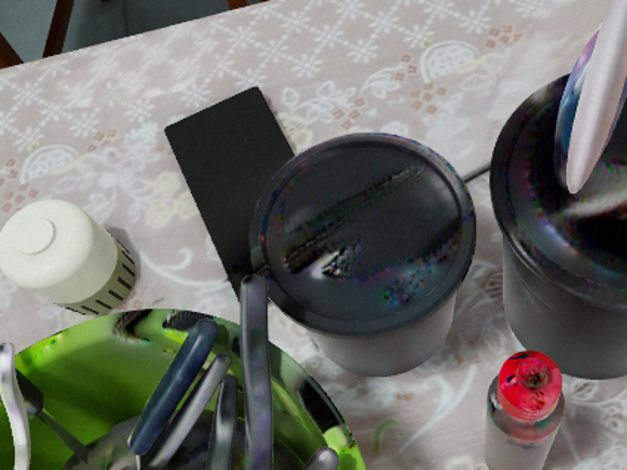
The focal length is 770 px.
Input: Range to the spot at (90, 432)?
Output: About 44.7 cm.
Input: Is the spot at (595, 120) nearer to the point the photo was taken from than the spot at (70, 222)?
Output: Yes.
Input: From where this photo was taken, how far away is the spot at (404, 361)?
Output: About 45.7 cm.
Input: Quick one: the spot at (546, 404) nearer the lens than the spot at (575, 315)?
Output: Yes.
